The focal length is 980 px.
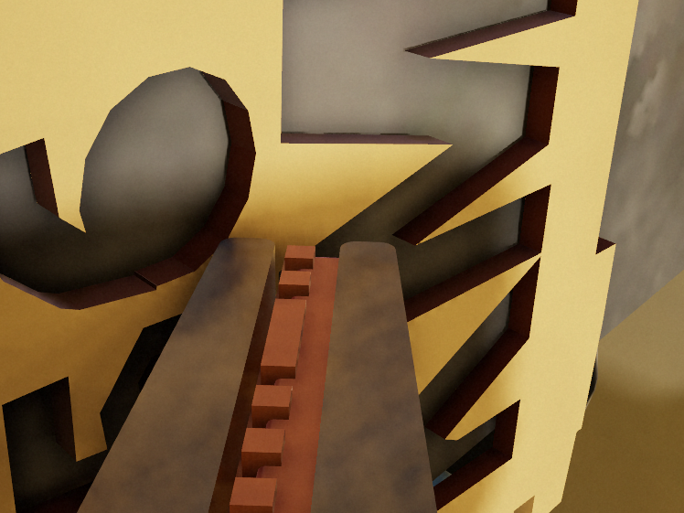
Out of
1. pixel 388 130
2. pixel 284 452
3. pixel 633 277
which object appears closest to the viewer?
pixel 284 452

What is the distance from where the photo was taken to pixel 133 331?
0.070m

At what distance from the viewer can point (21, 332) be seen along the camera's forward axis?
0.064 meters

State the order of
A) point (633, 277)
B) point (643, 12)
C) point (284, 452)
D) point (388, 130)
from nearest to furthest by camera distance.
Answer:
point (284, 452), point (388, 130), point (643, 12), point (633, 277)

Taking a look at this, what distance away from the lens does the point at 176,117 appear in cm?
7.0

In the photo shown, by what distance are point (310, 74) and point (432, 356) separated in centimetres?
3.2

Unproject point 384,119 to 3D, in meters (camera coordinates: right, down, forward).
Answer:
(0.004, -0.012, 0.085)

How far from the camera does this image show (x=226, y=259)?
0.069 metres

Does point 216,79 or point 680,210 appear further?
point 680,210

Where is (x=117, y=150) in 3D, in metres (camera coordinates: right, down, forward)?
(-0.015, -0.007, 0.068)

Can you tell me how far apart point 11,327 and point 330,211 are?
27mm

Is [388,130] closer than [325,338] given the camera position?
No

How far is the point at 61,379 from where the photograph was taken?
6.8 cm

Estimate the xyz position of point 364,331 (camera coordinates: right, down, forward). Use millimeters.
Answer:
(1, 5, 61)

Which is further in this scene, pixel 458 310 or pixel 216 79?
pixel 458 310

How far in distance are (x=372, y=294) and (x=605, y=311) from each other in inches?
2.68

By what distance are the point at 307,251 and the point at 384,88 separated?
0.067 feet

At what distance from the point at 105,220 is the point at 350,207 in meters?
0.021

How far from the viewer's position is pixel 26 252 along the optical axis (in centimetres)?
6.6

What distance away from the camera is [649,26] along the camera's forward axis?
10.9cm

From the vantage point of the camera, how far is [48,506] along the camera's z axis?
0.239ft

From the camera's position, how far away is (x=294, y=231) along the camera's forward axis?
0.253 feet
